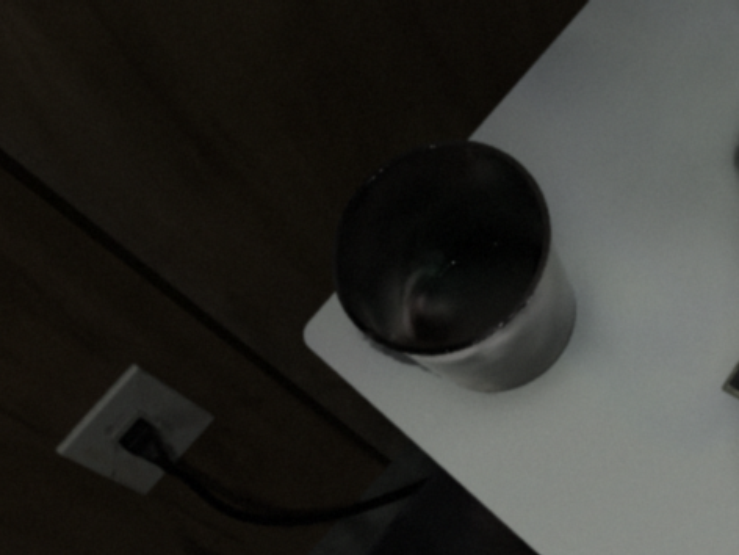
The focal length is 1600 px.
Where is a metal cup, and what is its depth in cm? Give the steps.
Position in the image: (472, 217)
Endpoints: (410, 149), (486, 391)
Span in pixels = √((486 − 410)² + (391 − 149)²) = 254 px
Real span ≈ 8.7 cm
Depth = focal length × real span / span in pixels = 1600 × 8.7 / 254 = 54.8 cm
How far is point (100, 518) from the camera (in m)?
1.239
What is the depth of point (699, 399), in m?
0.532
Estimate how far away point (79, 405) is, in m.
1.107
